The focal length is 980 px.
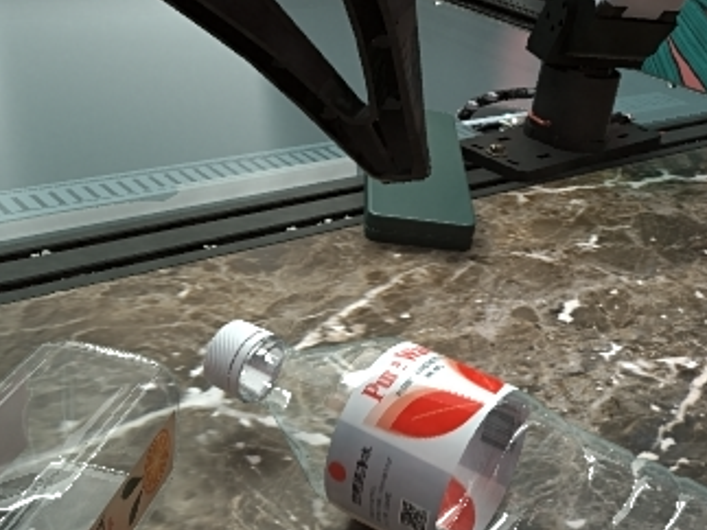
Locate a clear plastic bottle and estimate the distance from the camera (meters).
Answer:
[419,445], 0.322 meters

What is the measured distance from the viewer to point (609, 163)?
0.774m

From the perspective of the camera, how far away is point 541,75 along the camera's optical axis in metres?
0.760

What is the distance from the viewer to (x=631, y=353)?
1.656 ft

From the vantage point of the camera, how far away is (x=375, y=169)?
20.4cm

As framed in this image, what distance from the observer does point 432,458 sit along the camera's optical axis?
1.048ft

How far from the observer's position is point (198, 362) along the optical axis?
0.453m

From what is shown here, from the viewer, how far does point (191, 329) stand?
0.478m

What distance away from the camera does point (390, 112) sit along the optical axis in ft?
0.633

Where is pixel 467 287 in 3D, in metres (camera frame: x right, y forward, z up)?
(0.065, 0.551, -0.013)
